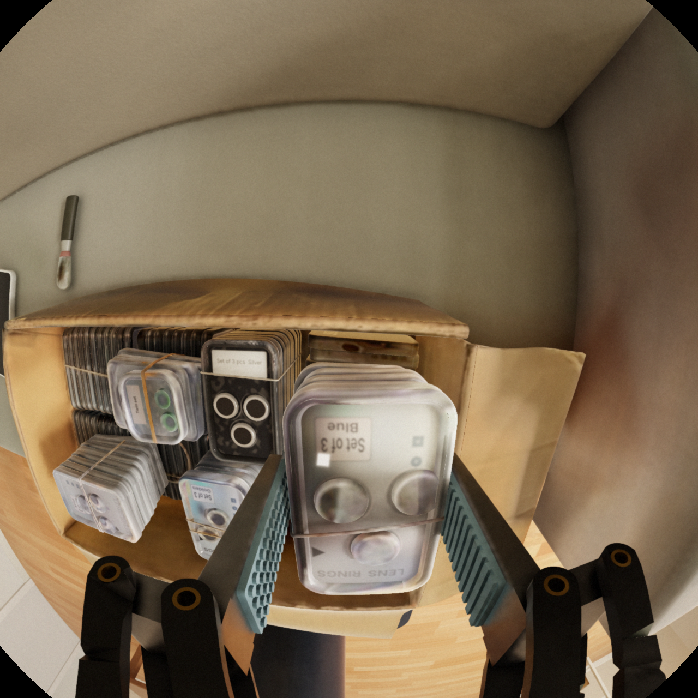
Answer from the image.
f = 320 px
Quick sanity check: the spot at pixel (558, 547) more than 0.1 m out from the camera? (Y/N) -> Y
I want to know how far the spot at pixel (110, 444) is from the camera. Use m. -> ~0.224 m
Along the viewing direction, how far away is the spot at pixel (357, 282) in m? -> ~0.277 m
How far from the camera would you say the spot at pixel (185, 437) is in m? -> ~0.195 m
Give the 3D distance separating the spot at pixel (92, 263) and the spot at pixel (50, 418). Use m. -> ~0.178 m
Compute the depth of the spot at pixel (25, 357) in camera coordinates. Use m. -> ~0.183 m
